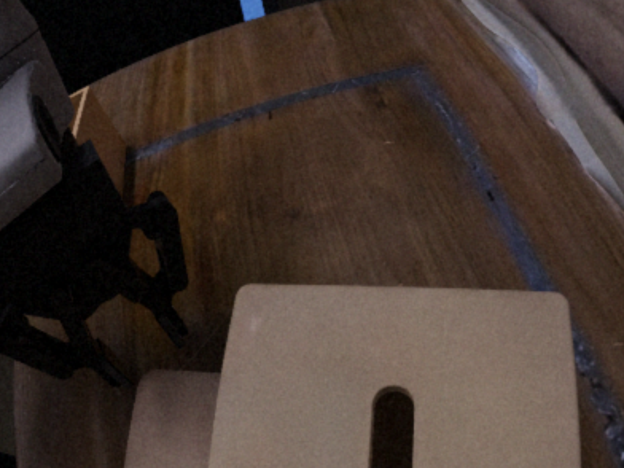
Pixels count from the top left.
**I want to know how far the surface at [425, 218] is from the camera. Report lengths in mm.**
340 millimeters

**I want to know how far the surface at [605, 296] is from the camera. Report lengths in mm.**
273 millimeters

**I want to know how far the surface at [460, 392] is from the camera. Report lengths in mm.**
158 millimeters

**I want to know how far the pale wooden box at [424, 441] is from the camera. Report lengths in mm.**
151 millimeters

